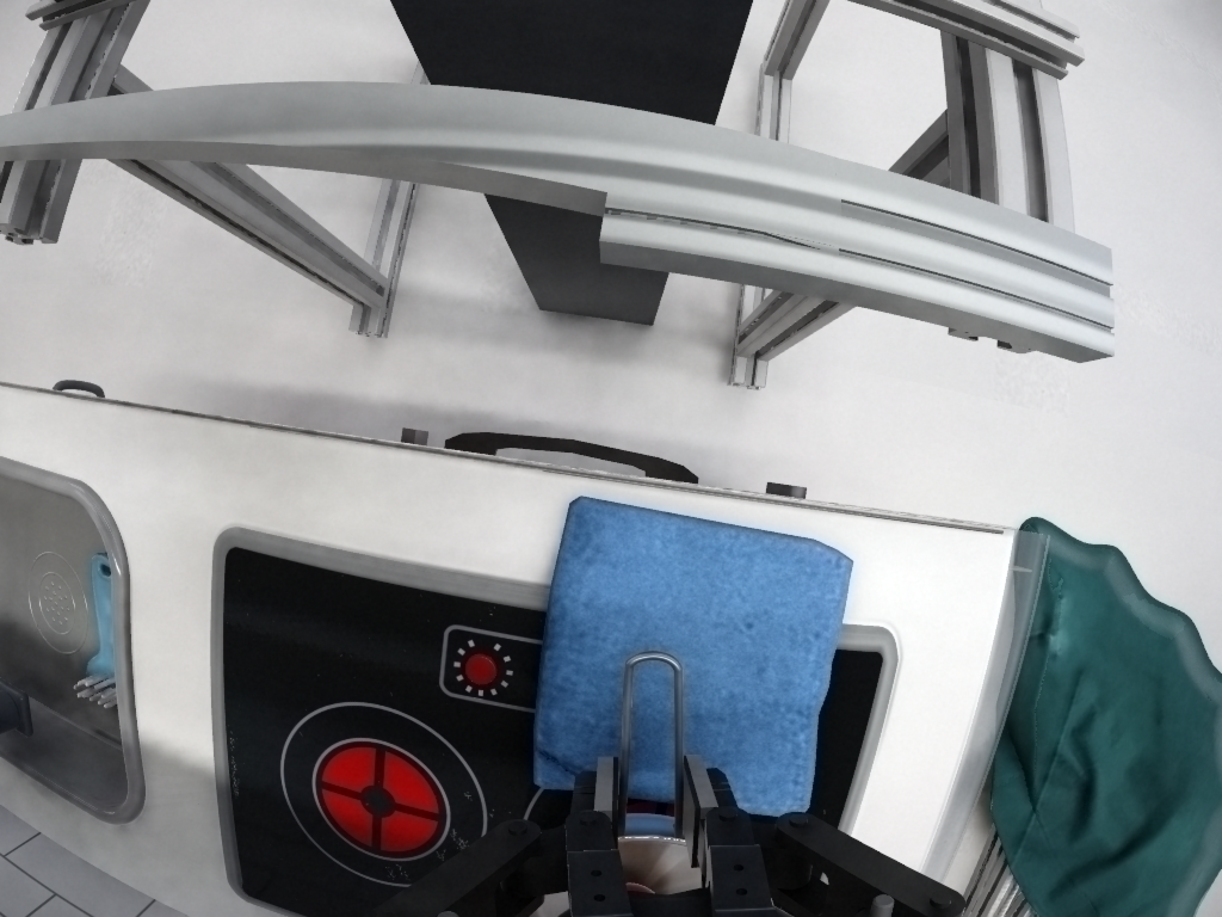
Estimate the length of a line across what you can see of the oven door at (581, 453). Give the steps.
Real size: about 15.3 cm
Opposite edges: (454, 436), (688, 469)
Size in pixels = sqrt((688 - 454)^2 + (469 - 436)^2) = 236 px
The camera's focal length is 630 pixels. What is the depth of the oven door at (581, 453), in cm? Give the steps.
Depth = focal length * real size / size in pixels = 630 * 15.3 / 236 = 40.8 cm
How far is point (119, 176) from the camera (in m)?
0.757
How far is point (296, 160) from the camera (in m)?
0.178
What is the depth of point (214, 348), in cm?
75.6
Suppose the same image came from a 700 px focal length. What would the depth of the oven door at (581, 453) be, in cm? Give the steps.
Depth = focal length * real size / size in pixels = 700 * 15.3 / 236 = 45.4 cm
